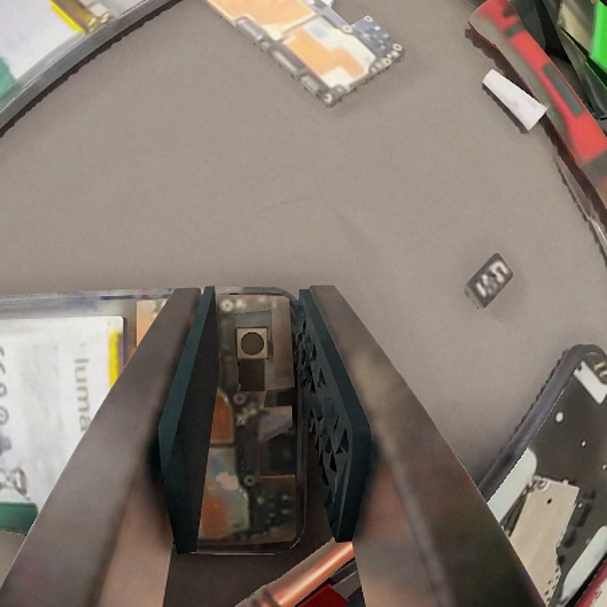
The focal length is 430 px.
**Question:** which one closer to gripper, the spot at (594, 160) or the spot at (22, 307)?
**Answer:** the spot at (22, 307)

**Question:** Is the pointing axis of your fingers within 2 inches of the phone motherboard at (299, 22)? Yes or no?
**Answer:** no

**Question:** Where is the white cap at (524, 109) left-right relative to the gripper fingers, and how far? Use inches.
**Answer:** right by 3.4 inches

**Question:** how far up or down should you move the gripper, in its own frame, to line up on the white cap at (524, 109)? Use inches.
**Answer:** up by 2.5 inches

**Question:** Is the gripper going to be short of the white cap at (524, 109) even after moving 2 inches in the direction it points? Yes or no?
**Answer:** no

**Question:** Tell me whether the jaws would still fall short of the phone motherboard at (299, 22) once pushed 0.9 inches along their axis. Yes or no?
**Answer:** yes

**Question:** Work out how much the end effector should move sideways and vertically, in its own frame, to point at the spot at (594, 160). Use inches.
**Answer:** right by 4.4 inches, then up by 2.0 inches

